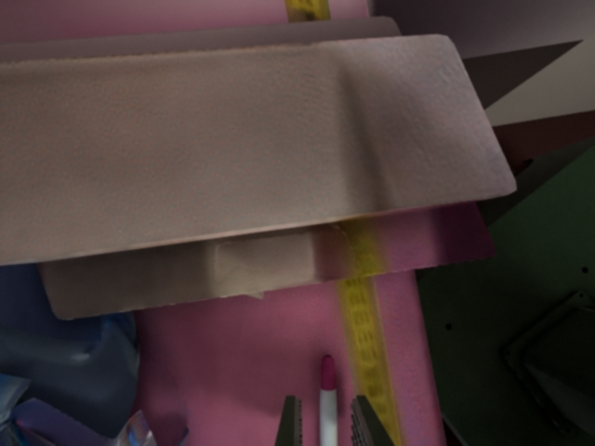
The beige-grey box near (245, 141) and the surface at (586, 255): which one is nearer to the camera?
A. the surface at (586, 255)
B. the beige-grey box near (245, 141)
B
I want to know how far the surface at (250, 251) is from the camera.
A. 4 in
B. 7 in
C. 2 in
B
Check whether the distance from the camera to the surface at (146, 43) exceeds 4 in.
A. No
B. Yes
B
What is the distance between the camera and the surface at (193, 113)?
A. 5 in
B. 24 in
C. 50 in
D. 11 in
A
